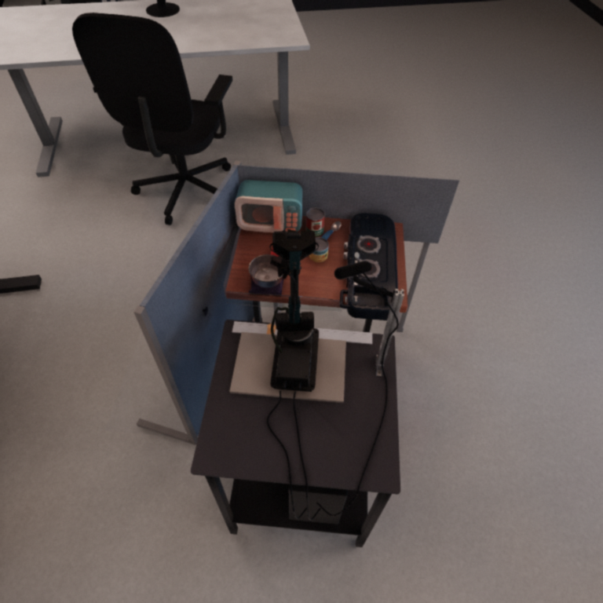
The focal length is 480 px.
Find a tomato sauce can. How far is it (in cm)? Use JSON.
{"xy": [318, 214], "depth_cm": 168.3}
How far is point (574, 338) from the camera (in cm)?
233.3
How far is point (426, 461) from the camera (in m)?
1.95
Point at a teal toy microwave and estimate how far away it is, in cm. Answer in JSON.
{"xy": [261, 205], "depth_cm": 163.9}
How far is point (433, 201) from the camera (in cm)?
169.1
